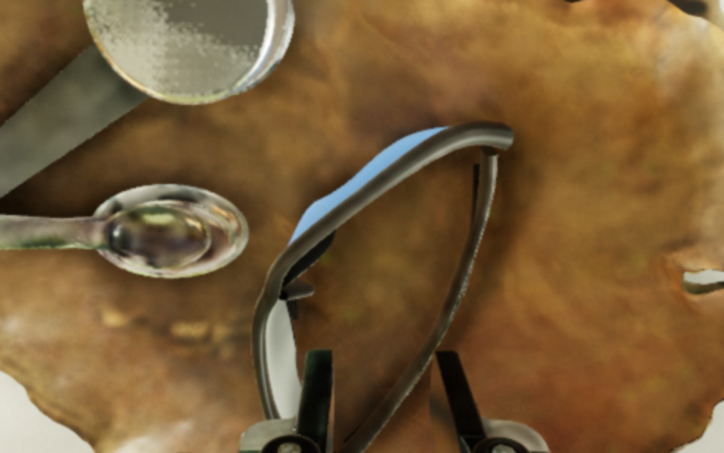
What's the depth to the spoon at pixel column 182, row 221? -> Approx. 20.1 centimeters
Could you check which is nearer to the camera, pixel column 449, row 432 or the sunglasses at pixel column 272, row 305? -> Pixel column 449, row 432
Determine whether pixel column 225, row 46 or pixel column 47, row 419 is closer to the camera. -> Pixel column 225, row 46
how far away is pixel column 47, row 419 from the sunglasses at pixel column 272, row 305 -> Approx. 15.7 centimeters
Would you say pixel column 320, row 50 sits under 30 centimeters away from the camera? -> Yep
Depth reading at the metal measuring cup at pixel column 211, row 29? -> Approx. 14.5 centimeters
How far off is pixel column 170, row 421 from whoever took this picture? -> Approx. 21.5 centimeters
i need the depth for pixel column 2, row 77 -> Approx. 18.3 centimeters
